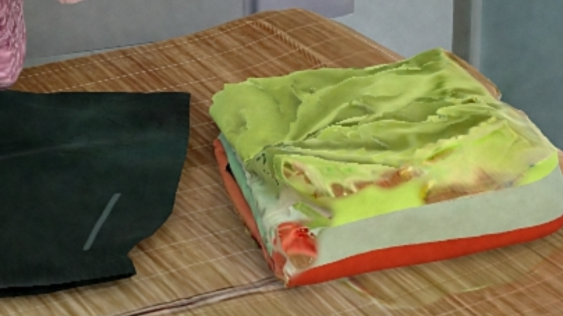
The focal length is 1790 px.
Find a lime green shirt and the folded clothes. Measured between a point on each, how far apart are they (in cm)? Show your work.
Lime green shirt: pixel (385, 156), depth ≈ 181.3 cm
Folded clothes: pixel (466, 215), depth ≈ 180.8 cm
Gap in the image plane ≈ 10.1 cm
Depth gap = 181.3 - 180.8 = 0.5 cm
Distance = √(gap in the image plane² + depth gap²) = √(10.1² + 0.5²) = 10.1 cm
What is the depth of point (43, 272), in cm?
179.1
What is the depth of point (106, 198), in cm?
194.9
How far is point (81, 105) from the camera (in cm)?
220.2
